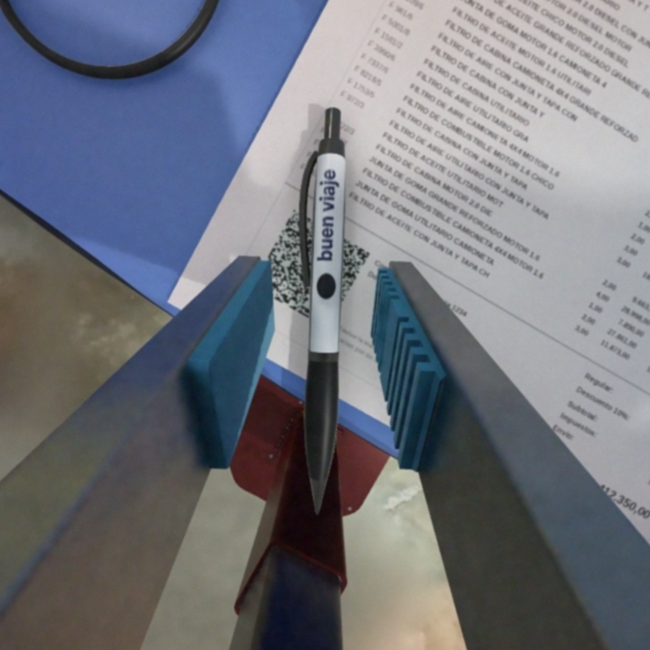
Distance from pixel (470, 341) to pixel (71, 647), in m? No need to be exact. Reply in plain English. The direct distance between pixel (71, 647) and pixel (470, 341) works out to 0.05 meters.
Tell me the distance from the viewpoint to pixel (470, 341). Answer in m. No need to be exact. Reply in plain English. The estimated depth of pixel (470, 341) from the camera is 0.05 meters.
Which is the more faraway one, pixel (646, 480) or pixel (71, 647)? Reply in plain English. Of pixel (646, 480) and pixel (71, 647), the more remote from the camera is pixel (646, 480).
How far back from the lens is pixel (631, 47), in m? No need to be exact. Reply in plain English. The depth of pixel (631, 47) is 0.10 meters.
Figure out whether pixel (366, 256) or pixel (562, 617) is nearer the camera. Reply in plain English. Between pixel (366, 256) and pixel (562, 617), the nearer to the camera turns out to be pixel (562, 617).
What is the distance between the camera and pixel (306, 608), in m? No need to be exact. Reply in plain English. Judging by eye, pixel (306, 608) is 0.41 meters from the camera.
